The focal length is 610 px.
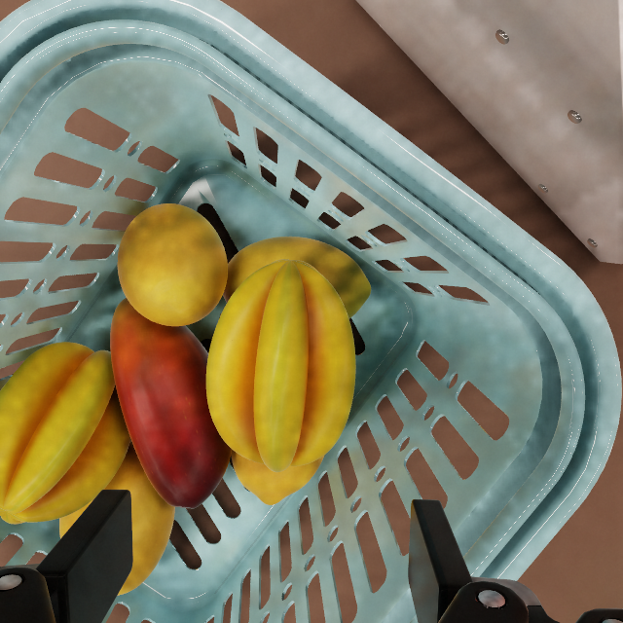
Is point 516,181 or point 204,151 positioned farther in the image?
point 516,181

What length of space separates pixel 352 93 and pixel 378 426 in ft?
0.634

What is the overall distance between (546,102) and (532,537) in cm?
18.0

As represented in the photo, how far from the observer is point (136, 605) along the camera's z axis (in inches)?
14.92

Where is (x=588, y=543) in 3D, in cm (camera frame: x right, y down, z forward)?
(18.3, 15.3, 40.0)

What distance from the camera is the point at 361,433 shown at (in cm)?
38.8

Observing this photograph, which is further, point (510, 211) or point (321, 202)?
point (510, 211)

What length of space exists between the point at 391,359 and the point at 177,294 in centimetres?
14.4

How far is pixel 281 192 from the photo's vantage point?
32.6 cm

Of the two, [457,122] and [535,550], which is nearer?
[535,550]

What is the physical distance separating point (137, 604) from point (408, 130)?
33.5 centimetres

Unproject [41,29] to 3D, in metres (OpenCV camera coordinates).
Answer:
(-0.079, -0.082, 0.177)

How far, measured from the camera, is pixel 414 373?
0.335m

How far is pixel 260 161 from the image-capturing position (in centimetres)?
27.6

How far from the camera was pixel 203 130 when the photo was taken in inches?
11.06

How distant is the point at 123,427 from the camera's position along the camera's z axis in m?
0.338

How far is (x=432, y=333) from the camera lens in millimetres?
334
